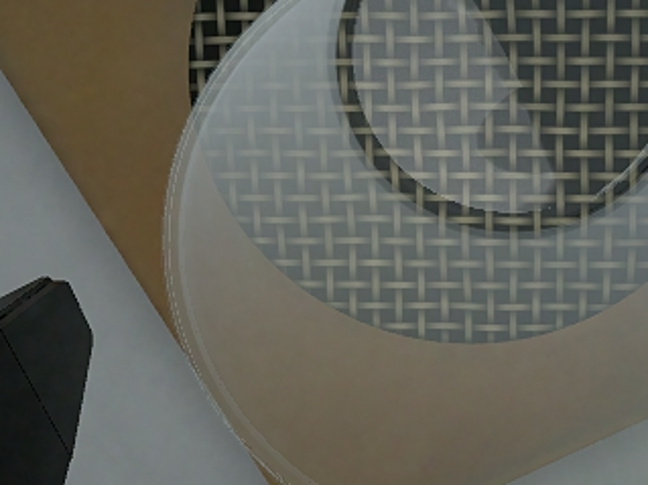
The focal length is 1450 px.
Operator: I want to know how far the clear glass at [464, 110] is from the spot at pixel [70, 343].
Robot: Just about 12.3 centimeters.
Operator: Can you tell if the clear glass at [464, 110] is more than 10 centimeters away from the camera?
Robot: Yep
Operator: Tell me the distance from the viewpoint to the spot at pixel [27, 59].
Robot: Looks like 27.2 centimeters.
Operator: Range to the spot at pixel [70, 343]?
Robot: It's roughly 15.4 centimeters from the lens.
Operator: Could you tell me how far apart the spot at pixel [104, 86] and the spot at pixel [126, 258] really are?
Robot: Just about 3.4 centimeters.
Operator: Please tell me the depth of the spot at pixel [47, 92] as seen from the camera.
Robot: Around 27.4 centimeters.
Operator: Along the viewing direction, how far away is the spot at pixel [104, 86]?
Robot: Roughly 27.2 centimeters from the viewpoint.
